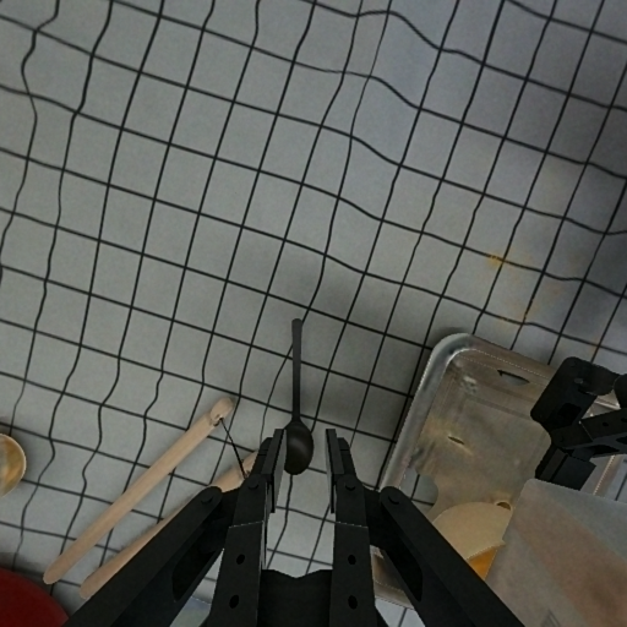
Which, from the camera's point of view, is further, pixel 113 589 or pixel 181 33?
pixel 181 33

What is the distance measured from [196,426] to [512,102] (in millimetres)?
384

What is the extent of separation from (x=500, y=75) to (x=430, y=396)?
10.75 inches

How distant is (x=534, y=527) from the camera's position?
128mm

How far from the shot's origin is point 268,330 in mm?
185

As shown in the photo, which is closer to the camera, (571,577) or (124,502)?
(571,577)

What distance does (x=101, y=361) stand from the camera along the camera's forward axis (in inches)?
7.34

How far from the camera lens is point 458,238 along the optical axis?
17.9cm

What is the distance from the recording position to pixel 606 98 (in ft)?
0.562

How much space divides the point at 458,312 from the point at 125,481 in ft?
1.147

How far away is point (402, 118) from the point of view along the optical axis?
17.2 centimetres

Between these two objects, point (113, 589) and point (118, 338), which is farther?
point (118, 338)

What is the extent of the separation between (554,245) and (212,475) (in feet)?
1.230

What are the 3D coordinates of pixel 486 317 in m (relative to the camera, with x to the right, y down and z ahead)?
(0.156, 0.004, 0.185)

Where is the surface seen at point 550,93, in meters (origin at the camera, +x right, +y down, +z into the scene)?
(0.198, -0.184, 0.171)

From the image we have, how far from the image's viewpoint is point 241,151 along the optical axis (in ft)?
0.569

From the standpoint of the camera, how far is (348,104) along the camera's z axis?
0.171 m
